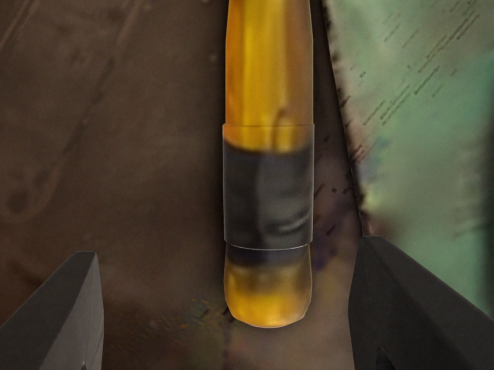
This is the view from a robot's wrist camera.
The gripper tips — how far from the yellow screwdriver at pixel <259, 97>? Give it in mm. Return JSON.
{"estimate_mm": 44}
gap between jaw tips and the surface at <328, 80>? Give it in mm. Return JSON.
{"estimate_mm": 64}
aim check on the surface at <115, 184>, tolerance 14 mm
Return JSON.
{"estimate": false}
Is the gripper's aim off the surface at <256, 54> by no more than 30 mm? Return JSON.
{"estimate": true}
